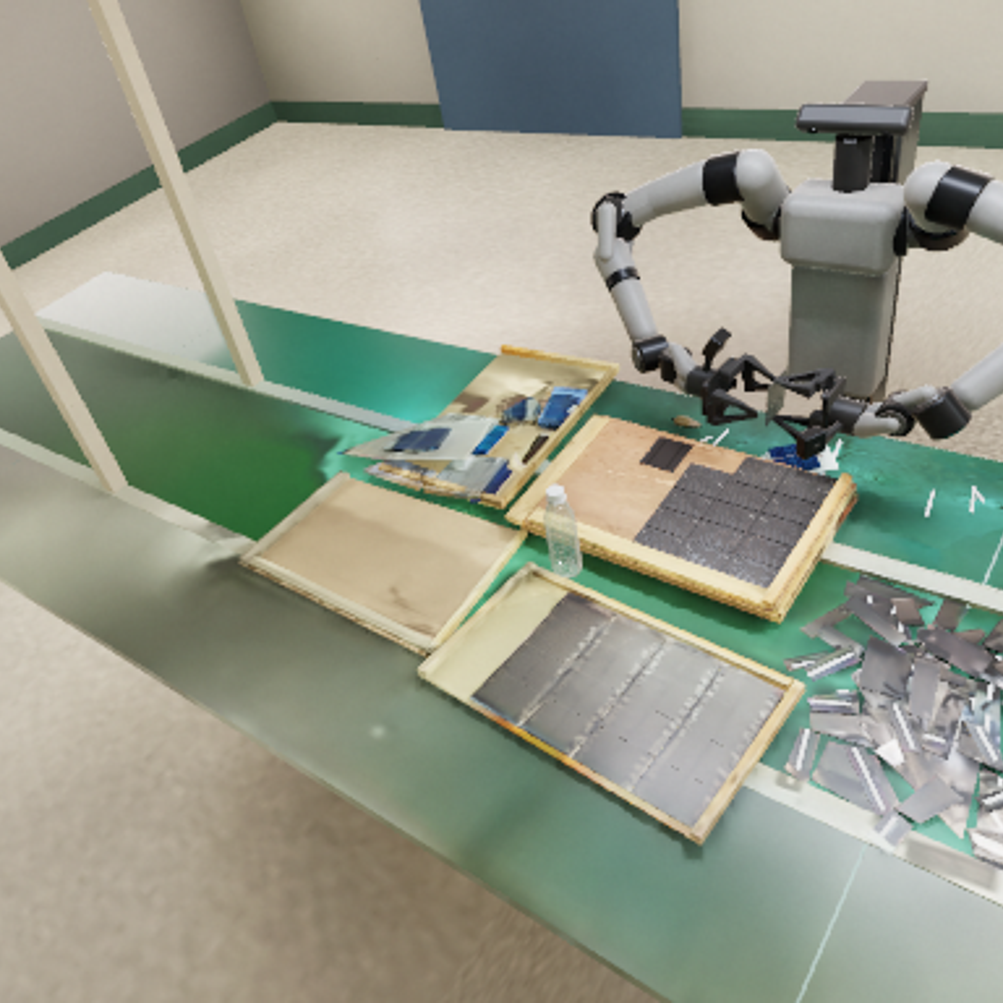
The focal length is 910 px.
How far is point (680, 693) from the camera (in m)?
1.32
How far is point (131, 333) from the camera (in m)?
2.67
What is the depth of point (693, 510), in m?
1.54
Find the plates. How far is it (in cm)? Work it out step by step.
Location: (568, 690)
Edges: (527, 637), (738, 760)
Span in the image = √((738 − 527)² + (760 − 637)²) = 244 px
Actual span ≈ 37.4 cm
Depth = focal length × actual span ÷ span in the image = 910 × 37.4 ÷ 244 = 139.5 cm
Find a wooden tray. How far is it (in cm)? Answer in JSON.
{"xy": [539, 374], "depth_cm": 204.0}
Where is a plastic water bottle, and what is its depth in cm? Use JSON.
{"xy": [562, 547], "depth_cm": 150.9}
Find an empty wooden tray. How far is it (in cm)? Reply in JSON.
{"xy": [424, 594], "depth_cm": 159.2}
